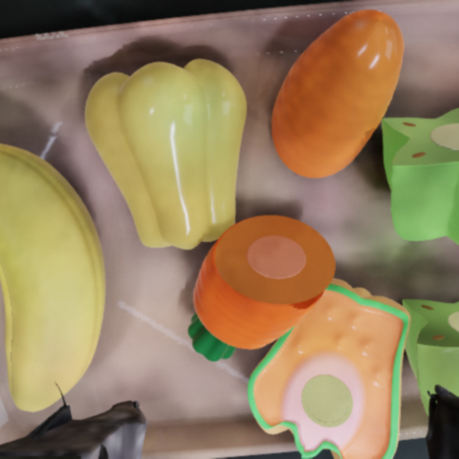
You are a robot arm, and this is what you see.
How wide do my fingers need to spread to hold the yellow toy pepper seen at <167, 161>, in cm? 4.3
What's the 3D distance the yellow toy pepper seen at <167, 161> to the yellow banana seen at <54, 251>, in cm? 4.1
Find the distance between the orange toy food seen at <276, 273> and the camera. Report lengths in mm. 133
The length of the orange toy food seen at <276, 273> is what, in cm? 5.4
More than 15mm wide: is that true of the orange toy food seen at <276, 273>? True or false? true
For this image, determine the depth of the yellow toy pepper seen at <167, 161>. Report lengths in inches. 5.1
